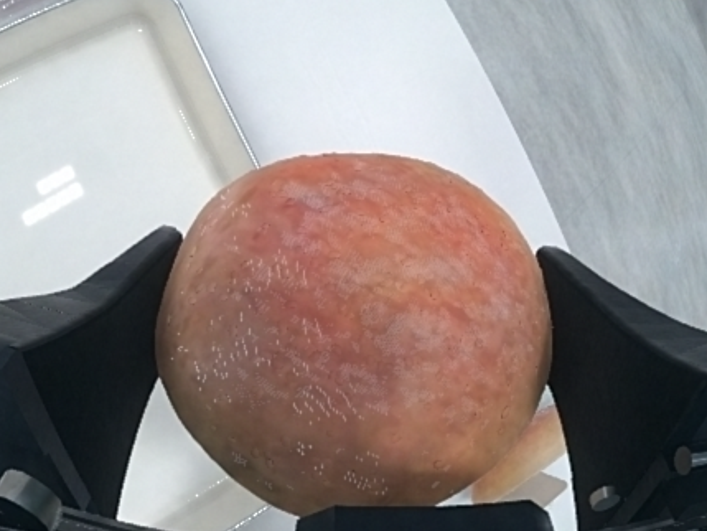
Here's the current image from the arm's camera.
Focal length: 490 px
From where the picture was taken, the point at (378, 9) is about 271 mm away.
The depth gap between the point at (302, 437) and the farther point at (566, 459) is 255 mm.
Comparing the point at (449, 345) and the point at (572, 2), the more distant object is the point at (572, 2).
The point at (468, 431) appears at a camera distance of 90 mm.
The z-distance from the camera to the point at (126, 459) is 93 mm.
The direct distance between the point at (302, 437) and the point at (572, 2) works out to 1871 mm.
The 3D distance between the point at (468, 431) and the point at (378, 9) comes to 261 mm.
